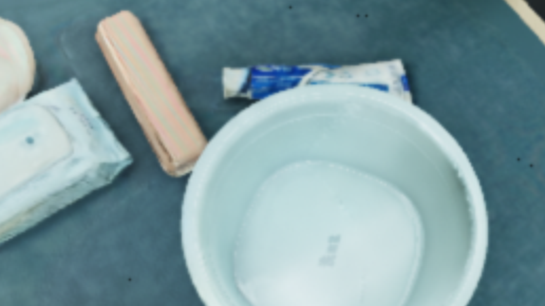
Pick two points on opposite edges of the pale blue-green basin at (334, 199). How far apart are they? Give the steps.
Actual span ≈ 25.2 cm
Edge pixels: (182, 230), (487, 230)
Span in pixels = 487 − 182 = 305 px
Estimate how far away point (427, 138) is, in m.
0.603
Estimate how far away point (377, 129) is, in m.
0.631
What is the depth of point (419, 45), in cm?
73.6
